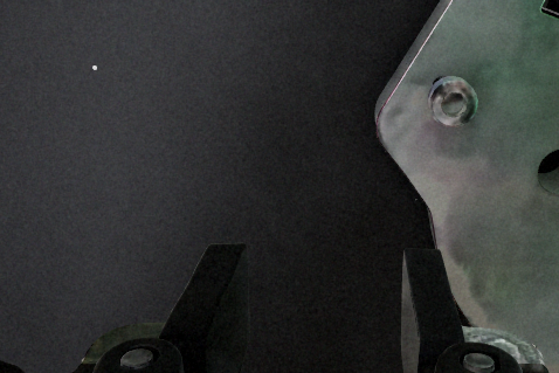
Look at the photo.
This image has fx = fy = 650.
From the fingertips, how far forward (along the gripper axis) is the bolt located at (455, 99)?
=> 5.6 cm
side-to-side offset of the bolt located at (455, 99) from fingertips
=> 3.4 cm to the right
Left or right of the claw is the point at (13, 327)?
=> left
